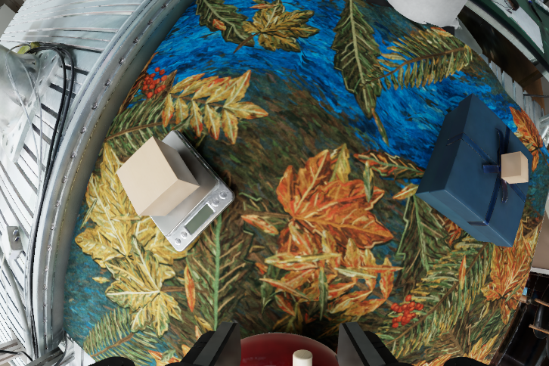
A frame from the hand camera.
fingertip plane to the wooden drum stick: 6.5 cm
axial distance tip to the silver kitchen scale near (195, 218): 18.3 cm
the spot at pixel (352, 193) distance from viewpoint: 28.6 cm
